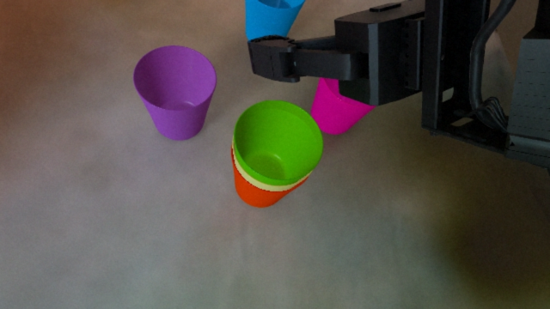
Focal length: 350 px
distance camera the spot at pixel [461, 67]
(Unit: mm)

Its depth is about 229 millimetres.

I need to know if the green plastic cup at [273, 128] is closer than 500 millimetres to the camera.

Yes.

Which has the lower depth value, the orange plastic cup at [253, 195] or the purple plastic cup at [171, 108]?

Looks like the orange plastic cup.

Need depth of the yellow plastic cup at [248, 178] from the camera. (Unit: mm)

About 304 millimetres from the camera.

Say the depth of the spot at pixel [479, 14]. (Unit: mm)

Its depth is about 210 millimetres.

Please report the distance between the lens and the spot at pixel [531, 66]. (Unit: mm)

156 millimetres from the camera.

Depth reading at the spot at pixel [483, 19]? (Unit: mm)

Its depth is about 210 millimetres.

